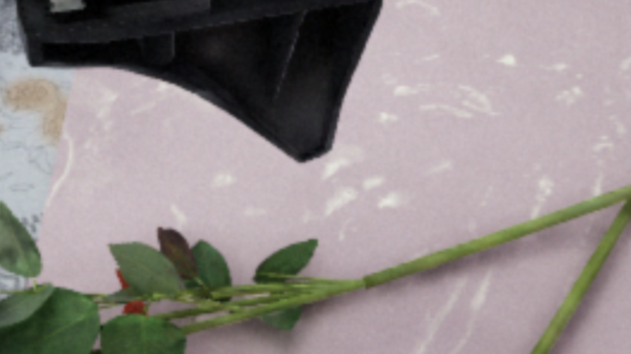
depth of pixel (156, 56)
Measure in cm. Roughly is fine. Approximately 30cm
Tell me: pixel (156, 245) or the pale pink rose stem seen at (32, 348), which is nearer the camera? The pale pink rose stem seen at (32, 348)
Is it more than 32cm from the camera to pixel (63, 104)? Yes
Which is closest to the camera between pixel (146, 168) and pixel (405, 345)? Pixel (405, 345)
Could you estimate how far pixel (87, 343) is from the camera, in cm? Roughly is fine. Approximately 38cm
